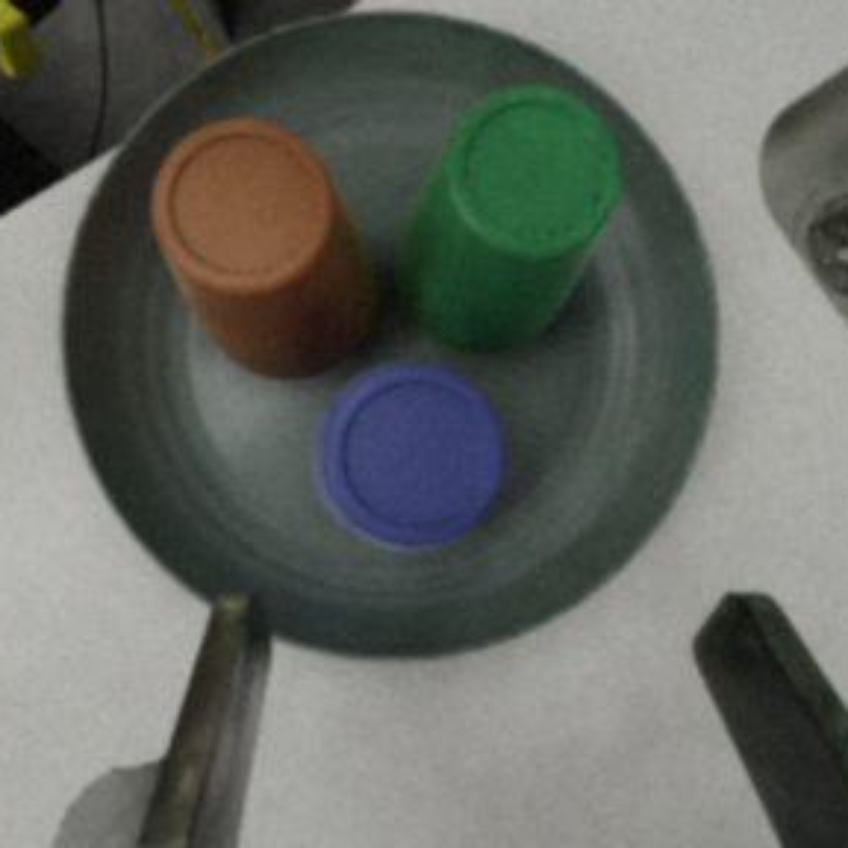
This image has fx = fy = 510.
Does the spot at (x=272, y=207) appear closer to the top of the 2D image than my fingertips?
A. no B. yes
B. yes
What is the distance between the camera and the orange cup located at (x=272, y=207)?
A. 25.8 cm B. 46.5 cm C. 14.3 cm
C. 14.3 cm
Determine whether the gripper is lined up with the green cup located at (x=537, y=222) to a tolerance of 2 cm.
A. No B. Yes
A. No
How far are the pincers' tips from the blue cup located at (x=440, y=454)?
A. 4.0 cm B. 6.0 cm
A. 4.0 cm
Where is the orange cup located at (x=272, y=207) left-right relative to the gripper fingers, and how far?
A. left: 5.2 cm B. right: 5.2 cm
A. left: 5.2 cm
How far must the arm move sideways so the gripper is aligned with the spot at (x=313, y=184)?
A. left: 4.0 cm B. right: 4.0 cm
A. left: 4.0 cm
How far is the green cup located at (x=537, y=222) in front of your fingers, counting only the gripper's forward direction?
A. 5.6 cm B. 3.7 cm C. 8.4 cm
C. 8.4 cm
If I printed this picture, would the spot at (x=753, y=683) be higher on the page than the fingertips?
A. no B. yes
A. no
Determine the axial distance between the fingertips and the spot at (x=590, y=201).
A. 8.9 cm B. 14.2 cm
A. 8.9 cm
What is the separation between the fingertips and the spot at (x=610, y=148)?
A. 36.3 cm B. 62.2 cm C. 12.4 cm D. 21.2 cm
C. 12.4 cm
